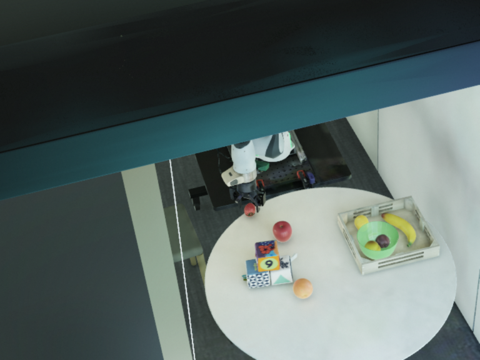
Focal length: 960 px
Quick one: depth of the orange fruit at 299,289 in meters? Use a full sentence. The range from the camera to the orange fruit at 299,289 is 3.40 meters.
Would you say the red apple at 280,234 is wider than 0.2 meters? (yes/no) No
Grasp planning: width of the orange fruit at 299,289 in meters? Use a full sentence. From the image, the width of the orange fruit at 299,289 is estimated at 0.07 meters.
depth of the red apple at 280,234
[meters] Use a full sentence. The red apple at 280,234 has a depth from the camera of 3.60 meters.
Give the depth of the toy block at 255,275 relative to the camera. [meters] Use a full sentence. The camera sees the toy block at 255,275 at a depth of 3.45 meters.
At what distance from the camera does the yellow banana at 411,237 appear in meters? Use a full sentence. The camera's distance to the yellow banana at 411,237 comes out to 3.57 meters.
